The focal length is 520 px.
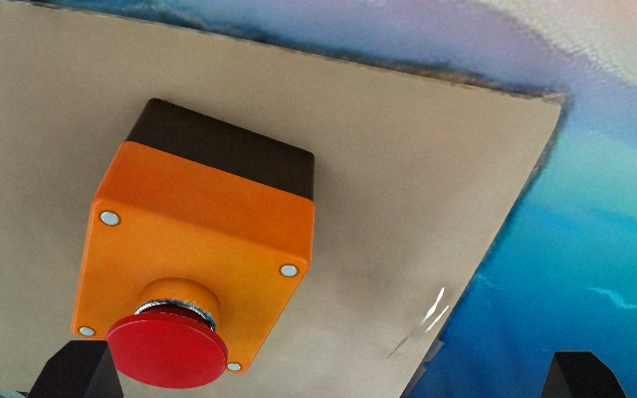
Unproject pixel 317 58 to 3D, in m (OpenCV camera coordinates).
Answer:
(-0.001, -0.051, 0.189)

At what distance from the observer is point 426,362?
12.96 inches

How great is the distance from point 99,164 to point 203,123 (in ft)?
0.189

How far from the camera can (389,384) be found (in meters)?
0.334

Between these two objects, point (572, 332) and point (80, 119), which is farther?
point (572, 332)

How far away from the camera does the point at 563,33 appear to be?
0.184 m

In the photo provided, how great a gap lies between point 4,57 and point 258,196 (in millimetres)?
109

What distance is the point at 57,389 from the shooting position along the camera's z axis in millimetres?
87

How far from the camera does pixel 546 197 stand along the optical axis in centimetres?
23.4

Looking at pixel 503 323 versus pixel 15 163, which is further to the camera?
pixel 503 323

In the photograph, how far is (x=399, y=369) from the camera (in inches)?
12.63

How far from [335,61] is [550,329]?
210 mm

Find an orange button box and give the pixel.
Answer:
(236, 252)

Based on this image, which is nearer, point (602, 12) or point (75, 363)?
point (75, 363)

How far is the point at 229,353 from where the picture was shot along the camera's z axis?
0.672 ft

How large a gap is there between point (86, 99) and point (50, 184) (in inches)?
2.05

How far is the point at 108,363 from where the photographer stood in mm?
97

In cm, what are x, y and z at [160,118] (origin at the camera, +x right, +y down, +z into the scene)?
(-5.8, -3.0, 19.1)
